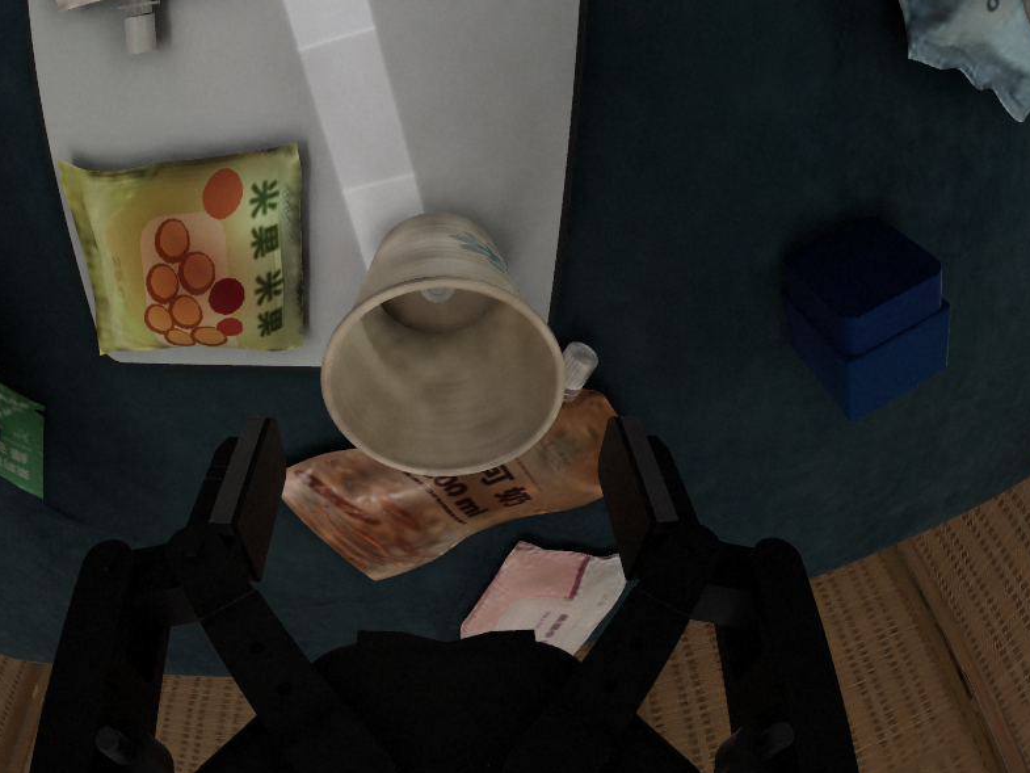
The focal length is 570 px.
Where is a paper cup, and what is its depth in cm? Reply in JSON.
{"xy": [474, 378], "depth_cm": 21.9}
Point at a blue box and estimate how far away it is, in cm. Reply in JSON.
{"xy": [894, 315], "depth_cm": 18.2}
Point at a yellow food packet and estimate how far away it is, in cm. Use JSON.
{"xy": [158, 259], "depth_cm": 20.3}
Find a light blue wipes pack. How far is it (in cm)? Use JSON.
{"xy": [982, 9], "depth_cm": 12.1}
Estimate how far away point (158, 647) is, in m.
0.101
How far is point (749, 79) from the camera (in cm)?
19.3
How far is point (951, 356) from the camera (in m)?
0.270
